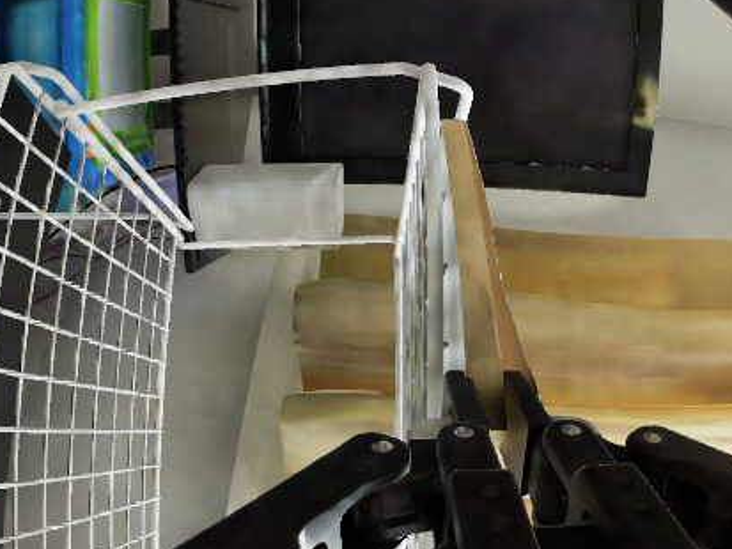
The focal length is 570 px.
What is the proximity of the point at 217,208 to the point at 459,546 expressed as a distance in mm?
709

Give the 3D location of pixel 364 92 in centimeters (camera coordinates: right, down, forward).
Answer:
(-0.3, -27.7, 84.2)

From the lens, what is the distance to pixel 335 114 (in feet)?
2.817

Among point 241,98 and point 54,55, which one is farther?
point 241,98

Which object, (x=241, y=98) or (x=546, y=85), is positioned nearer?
(x=546, y=85)

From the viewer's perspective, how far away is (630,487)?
0.087 metres

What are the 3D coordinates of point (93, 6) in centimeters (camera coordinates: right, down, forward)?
(-35.7, -35.5, 63.5)

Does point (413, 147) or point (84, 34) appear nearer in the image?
point (413, 147)

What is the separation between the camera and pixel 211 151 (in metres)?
0.839

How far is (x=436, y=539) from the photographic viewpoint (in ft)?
0.377

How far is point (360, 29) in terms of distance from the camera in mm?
805

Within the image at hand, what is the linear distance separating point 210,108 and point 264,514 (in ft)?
2.664

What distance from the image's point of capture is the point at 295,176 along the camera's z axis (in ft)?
2.447

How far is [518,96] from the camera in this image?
0.821 meters

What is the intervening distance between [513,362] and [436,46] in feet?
2.414

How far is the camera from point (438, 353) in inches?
7.22

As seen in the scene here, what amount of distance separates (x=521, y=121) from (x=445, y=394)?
0.762m
